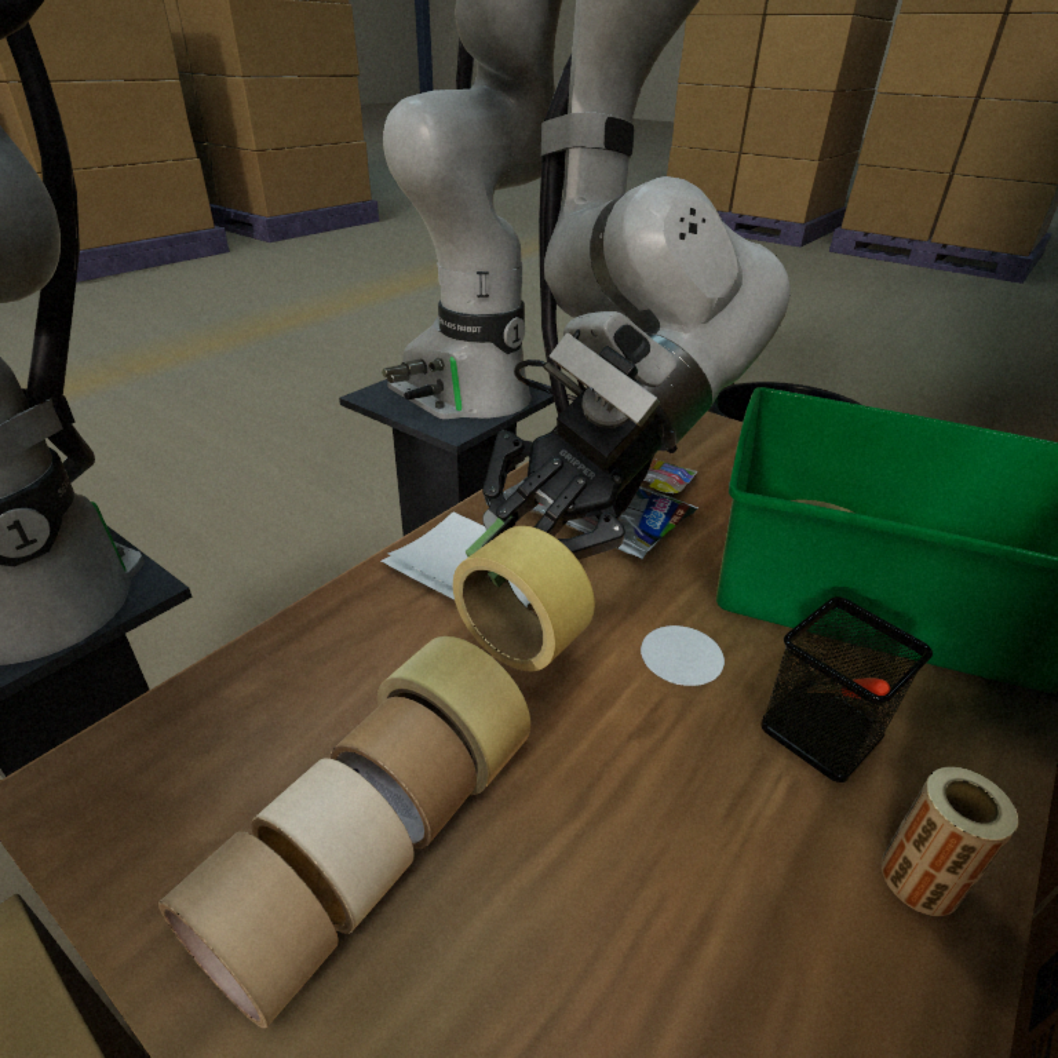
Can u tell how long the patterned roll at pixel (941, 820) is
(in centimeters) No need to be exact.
10
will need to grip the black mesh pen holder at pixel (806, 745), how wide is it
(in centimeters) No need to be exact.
9
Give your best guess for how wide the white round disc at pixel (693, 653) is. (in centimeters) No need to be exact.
7
